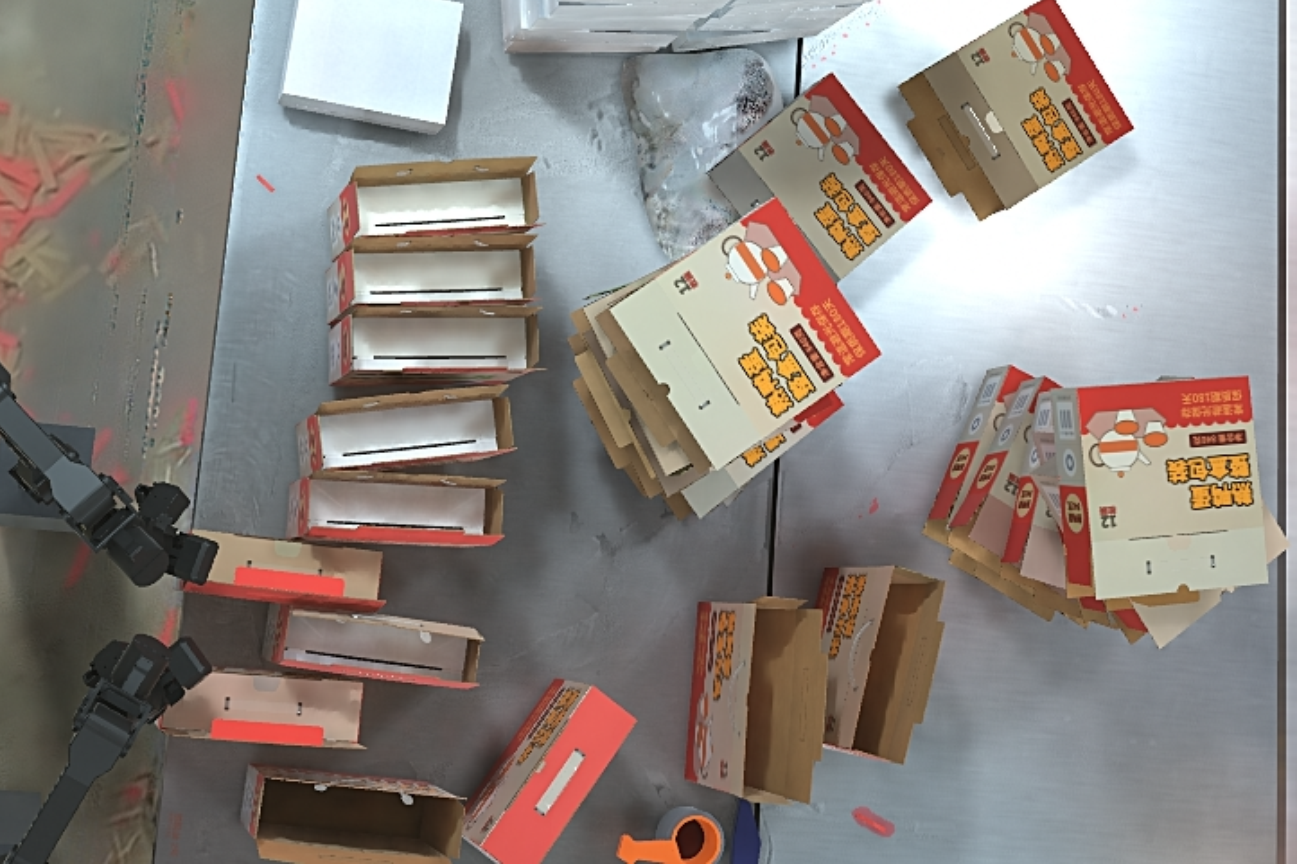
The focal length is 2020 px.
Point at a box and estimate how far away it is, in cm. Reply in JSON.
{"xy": [811, 133], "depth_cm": 337.0}
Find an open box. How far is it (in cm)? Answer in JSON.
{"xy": [309, 433], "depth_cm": 299.9}
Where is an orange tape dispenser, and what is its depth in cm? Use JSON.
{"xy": [699, 830], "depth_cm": 318.5}
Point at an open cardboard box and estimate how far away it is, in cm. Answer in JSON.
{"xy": [433, 823], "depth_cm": 299.5}
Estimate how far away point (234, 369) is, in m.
3.15
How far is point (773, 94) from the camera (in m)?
3.43
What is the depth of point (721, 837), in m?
3.14
